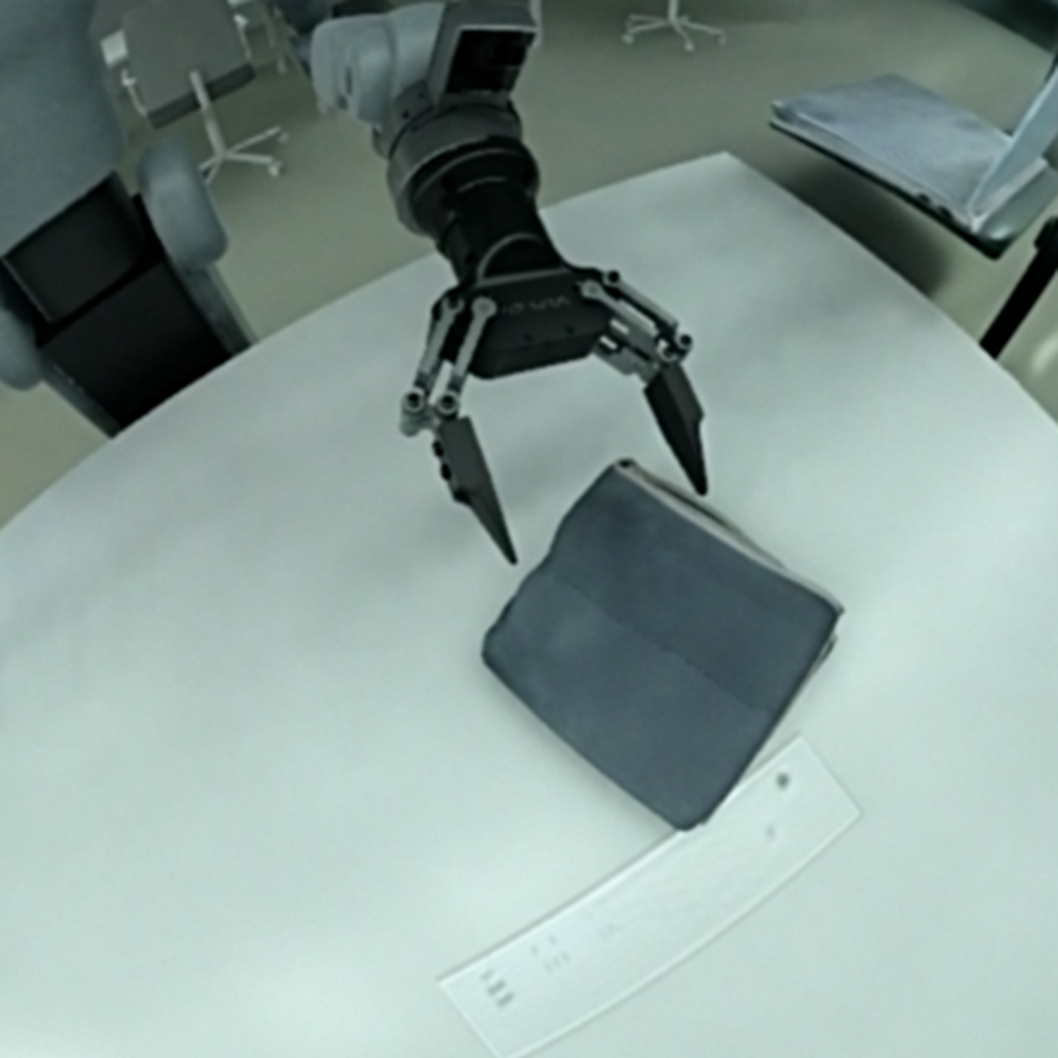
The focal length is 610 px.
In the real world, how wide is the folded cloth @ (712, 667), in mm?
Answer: 172 mm.
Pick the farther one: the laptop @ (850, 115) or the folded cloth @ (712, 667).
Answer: The laptop.
